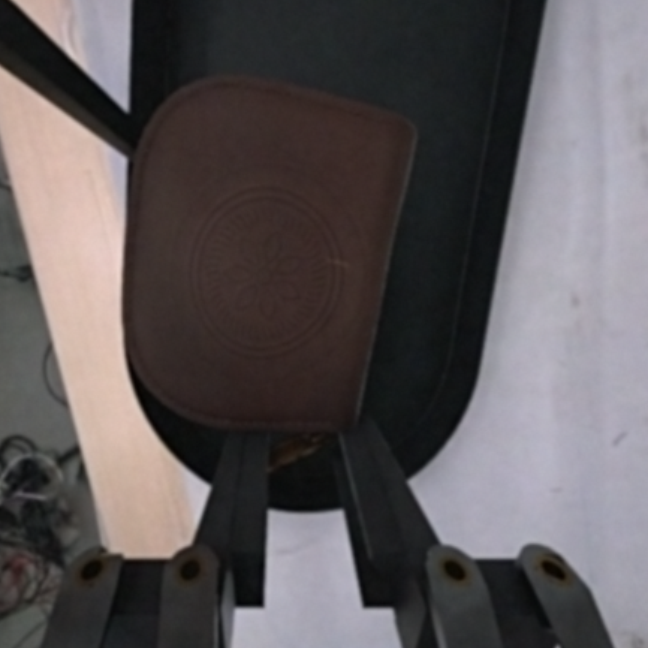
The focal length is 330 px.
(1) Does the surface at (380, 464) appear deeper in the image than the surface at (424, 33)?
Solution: nope
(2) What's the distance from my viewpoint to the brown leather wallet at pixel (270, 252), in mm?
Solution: 99
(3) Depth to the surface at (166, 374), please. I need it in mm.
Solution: 103
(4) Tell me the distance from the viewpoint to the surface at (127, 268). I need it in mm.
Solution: 99
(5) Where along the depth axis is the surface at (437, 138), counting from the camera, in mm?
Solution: 160
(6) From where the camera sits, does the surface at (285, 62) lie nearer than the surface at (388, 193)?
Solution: nope
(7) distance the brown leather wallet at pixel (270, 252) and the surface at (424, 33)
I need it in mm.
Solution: 133
